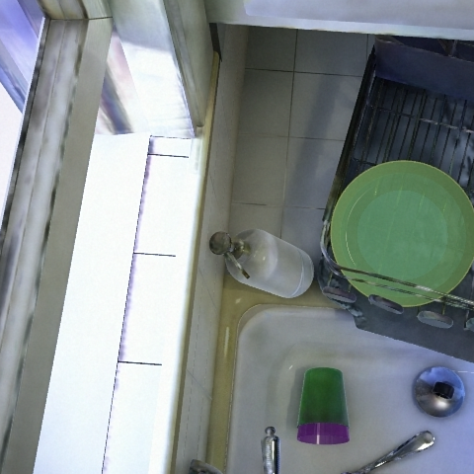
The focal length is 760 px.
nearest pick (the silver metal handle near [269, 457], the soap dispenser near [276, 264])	silver metal handle
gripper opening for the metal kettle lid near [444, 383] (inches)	3.0
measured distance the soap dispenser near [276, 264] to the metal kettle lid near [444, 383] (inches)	14.7
